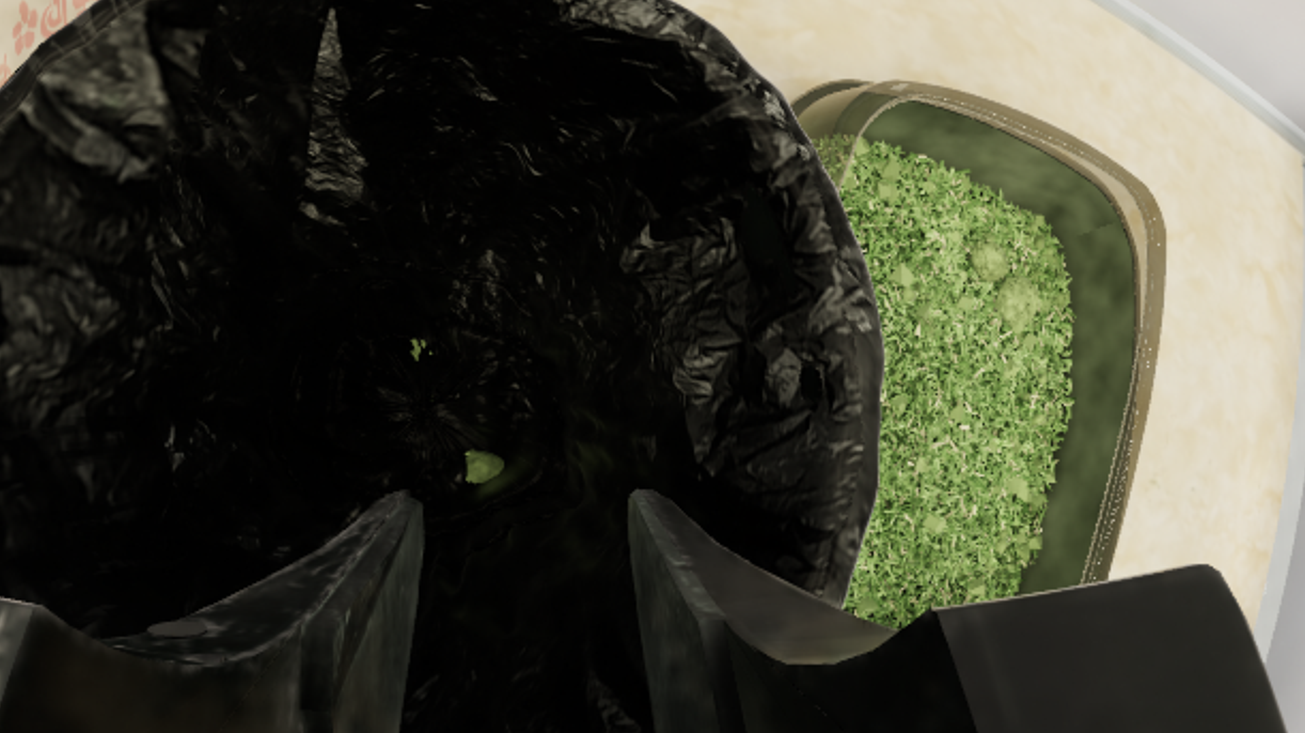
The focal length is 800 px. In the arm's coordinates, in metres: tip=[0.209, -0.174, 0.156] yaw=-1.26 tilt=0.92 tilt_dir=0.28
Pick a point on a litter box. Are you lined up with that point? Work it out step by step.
Litter box: at (1088, 528)
Going straight down, the gripper lands at: (517, 456)
Error right in the picture ≈ 0.335 m
Error up in the picture ≈ -0.054 m
Picture right, in the arm's axes = (cos(yaw), sin(yaw)) = (cos(-1.26), sin(-1.26)) = (0.306, -0.952)
Picture up, in the arm's axes = (-sin(yaw), cos(yaw)) = (0.952, 0.306)
Move = error right * picture right + error up * picture up = 0.335 * (0.306, -0.952) + (-0.054) * (0.952, 0.306) = (0.051, -0.335) m
Target = tip + move = (0.209, -0.174) + (0.051, -0.335) = (0.260, -0.509) m
Distance to move = sqrt(0.051^2 + (-0.335)^2) = 0.339 m
Lined up (within 0.02 m)? 0.339 >= 0.02, so no
